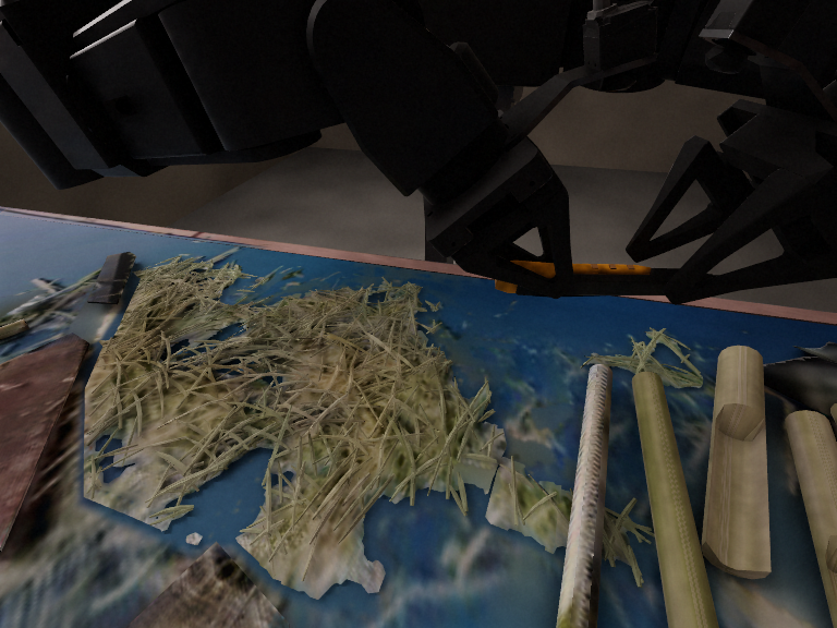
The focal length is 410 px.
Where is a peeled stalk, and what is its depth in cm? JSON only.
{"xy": [735, 389], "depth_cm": 30.1}
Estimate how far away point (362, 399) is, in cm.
32.4
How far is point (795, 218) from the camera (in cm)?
19.5
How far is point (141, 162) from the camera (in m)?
0.284
